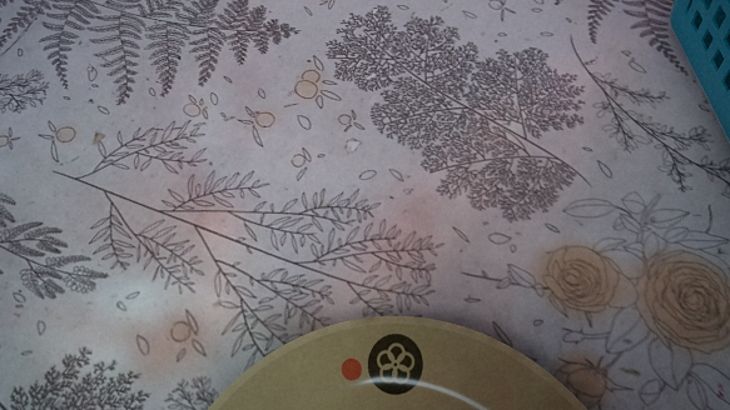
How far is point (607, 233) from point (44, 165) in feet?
0.78

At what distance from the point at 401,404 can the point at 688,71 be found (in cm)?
20.0

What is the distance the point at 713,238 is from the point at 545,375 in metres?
0.10

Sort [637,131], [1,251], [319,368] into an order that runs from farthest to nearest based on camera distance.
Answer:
1. [637,131]
2. [1,251]
3. [319,368]

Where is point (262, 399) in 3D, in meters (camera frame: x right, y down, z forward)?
(-0.034, 0.065, 0.167)

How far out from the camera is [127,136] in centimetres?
22.5

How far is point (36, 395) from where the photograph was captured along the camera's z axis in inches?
7.08

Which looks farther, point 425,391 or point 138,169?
point 138,169

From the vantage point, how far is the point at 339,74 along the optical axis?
238mm

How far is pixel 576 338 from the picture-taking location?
0.615 feet

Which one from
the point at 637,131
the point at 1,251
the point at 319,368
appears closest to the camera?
the point at 319,368

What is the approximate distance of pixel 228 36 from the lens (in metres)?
0.25

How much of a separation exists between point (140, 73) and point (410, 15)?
0.13 meters

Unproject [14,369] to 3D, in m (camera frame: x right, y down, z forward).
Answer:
(-0.128, 0.060, 0.184)

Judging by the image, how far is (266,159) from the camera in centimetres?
22.0

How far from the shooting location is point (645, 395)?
17.9 cm

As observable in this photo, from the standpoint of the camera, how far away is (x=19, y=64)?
0.24 m

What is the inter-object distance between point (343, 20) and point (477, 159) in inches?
3.87

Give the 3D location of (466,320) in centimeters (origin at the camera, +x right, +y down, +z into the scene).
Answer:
(3.8, 4.3, 19.0)

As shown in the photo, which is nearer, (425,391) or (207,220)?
(425,391)

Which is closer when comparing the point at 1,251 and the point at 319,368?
the point at 319,368

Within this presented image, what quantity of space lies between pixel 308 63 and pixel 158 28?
78mm

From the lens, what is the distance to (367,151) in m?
0.22
